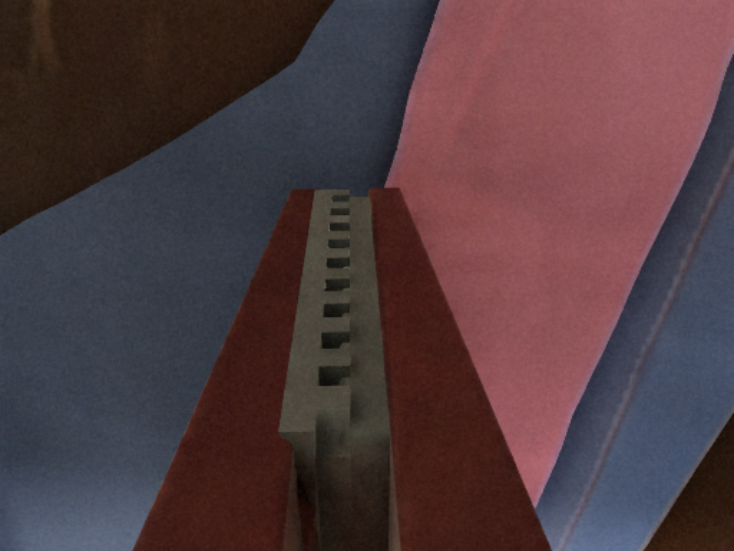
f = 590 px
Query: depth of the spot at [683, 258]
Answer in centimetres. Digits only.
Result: 12.4
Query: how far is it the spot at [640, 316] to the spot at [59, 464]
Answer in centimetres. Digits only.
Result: 13.6
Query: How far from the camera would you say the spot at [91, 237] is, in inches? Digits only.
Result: 4.8
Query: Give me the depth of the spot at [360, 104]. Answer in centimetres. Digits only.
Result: 11.5
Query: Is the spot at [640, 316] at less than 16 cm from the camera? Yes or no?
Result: yes
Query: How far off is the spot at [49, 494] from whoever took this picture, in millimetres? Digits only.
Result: 139
